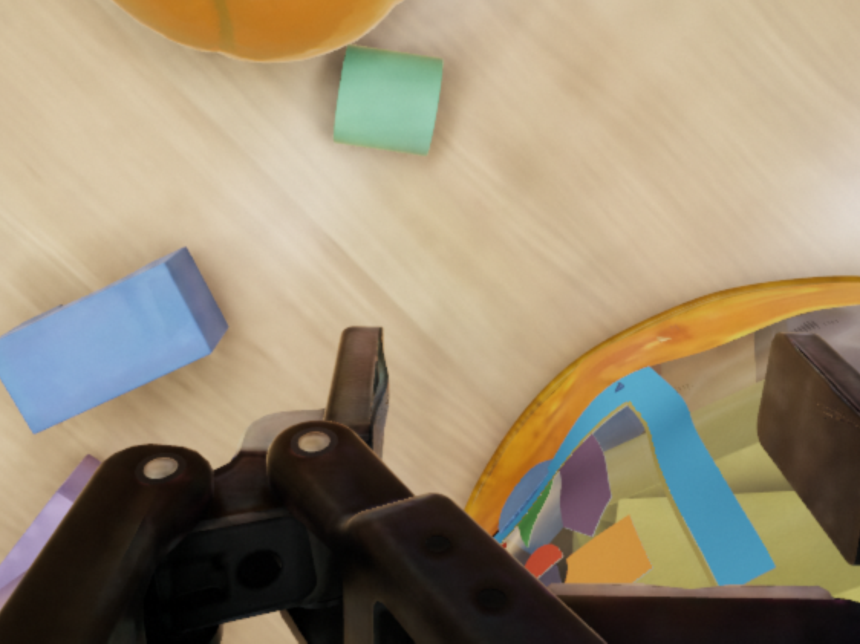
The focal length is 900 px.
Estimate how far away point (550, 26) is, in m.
0.34
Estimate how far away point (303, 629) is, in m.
0.12
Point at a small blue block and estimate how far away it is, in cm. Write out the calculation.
Position in the image: (159, 320)
Opposite edges: (6, 389), (211, 293)
Span in the image = √((211 - 6)² + (389 - 293)²) = 226 px
True span ≈ 8.2 cm
Distance from the camera = focal length × true span / span in the image = 900 × 8.2 / 226 = 32.7 cm
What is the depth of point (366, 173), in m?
0.35
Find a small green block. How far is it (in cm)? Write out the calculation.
Position in the image: (407, 87)
Opposite edges: (380, 149), (395, 50)
Span in the image = √((395 - 380)² + (149 - 50)²) = 100 px
True span ≈ 3.6 cm
Distance from the camera = focal length × true span / span in the image = 900 × 3.6 / 100 = 32.4 cm
